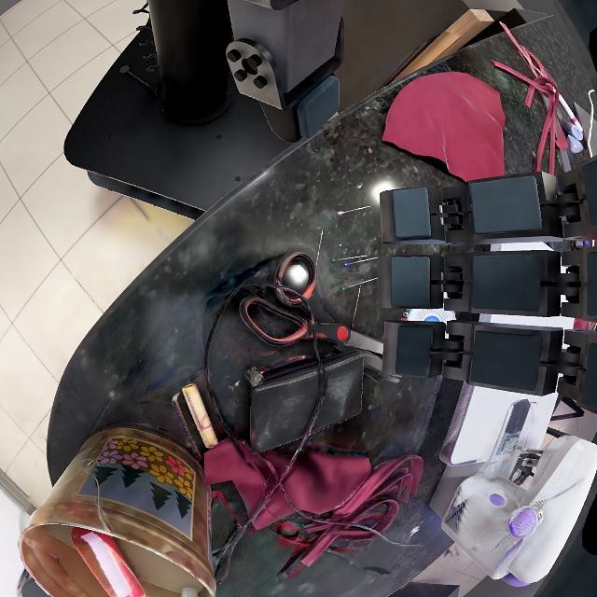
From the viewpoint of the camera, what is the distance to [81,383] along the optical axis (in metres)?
0.22

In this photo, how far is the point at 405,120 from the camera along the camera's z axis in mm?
292

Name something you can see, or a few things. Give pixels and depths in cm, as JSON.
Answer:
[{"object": "pink fan shaped fabric", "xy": [457, 118], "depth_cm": 31.6}, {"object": "thin dark cable", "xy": [214, 326], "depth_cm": 25.0}, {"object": "black zip pouch", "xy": [286, 396], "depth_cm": 25.1}]

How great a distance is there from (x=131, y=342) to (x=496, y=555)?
0.42 metres

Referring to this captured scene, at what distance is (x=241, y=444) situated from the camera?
0.25 m

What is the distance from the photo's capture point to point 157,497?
0.16 meters

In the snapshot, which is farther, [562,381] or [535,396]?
[535,396]

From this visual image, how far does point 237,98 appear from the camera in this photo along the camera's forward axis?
0.66 meters

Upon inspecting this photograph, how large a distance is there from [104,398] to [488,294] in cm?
29.8

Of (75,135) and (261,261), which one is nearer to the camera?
(261,261)

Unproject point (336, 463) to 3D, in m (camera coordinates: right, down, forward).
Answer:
(0.039, 0.172, 0.285)

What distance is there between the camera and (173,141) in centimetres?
63.0

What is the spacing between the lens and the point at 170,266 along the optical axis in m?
0.24

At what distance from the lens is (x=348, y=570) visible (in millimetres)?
309

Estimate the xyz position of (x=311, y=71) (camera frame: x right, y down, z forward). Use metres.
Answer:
(0.004, -0.073, 0.079)

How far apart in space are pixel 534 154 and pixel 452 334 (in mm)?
486

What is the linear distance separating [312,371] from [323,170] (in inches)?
7.34

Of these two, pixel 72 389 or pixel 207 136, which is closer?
pixel 72 389
